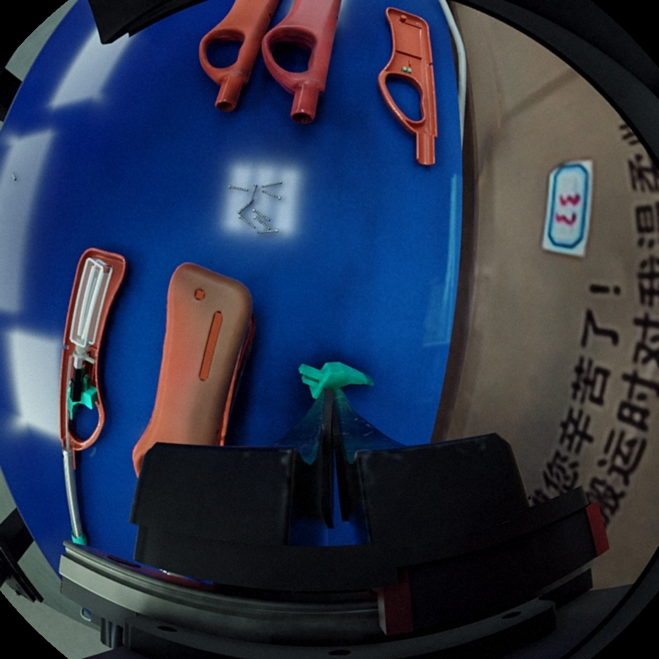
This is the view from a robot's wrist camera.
**Would lining up on the orange shell at pixel (250,26) mean heading right?**
no

**What's the left-right separation from the fingertips to the white cord, in mm?**
right: 113

**What's the z-distance of the clear gas tank from the camera, in mm?**
117

**How far in the gripper's pointing direction does the orange shell at pixel (250,26) lie beyond the fingertips, in mm?**
128

